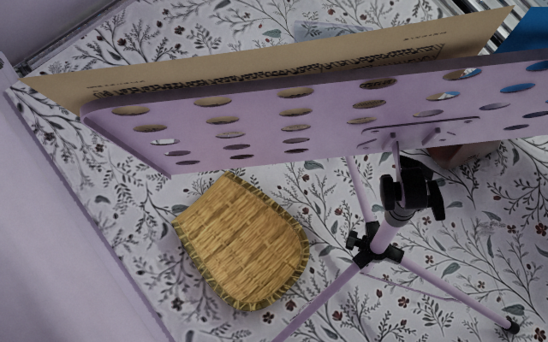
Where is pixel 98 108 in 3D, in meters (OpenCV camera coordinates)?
(-0.084, -0.030, 0.307)

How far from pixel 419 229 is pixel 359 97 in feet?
2.302

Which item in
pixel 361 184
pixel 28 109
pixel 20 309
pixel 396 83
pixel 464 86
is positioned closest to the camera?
pixel 396 83

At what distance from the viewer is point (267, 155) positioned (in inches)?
19.95

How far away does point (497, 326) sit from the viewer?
0.969 meters

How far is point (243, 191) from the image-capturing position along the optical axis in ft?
3.350

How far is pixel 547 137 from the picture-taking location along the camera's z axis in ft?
3.432

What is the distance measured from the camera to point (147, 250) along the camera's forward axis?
40.53 inches

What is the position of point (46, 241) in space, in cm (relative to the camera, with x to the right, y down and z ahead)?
(-28.7, 8.9, 80.4)

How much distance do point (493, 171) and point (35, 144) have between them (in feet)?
2.530

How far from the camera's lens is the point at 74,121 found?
1.098 metres

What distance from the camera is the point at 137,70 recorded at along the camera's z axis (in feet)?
0.904

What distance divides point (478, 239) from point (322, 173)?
26.7 centimetres

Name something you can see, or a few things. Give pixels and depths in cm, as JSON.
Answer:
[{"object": "music stand", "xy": [458, 126], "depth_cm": 45.9}, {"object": "woven scoop basket", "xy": [245, 232], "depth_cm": 102.2}]

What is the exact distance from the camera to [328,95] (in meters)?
0.341

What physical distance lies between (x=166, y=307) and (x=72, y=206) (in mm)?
237

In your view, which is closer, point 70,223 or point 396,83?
point 396,83

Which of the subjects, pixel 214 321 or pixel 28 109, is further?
pixel 28 109
